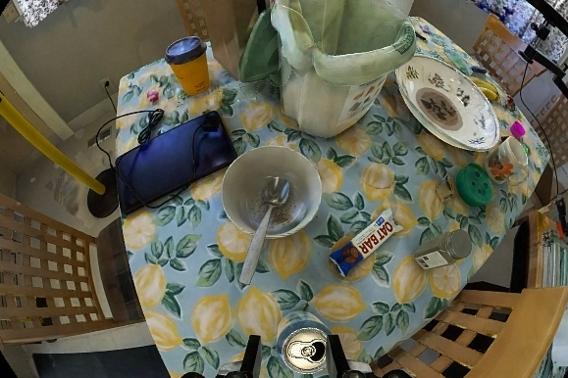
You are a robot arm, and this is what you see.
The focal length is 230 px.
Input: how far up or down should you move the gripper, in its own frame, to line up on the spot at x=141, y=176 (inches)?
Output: up by 4.7 in
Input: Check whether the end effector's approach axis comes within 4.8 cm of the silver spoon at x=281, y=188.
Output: no
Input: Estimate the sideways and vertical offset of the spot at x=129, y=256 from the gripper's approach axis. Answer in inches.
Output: left by 11.6 in / down by 1.0 in
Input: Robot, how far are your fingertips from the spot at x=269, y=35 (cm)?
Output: approximately 40.8 cm
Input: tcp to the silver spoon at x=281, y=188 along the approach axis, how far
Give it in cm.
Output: approximately 26.4 cm
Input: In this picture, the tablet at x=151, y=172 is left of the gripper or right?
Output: left
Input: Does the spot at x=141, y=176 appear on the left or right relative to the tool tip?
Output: left
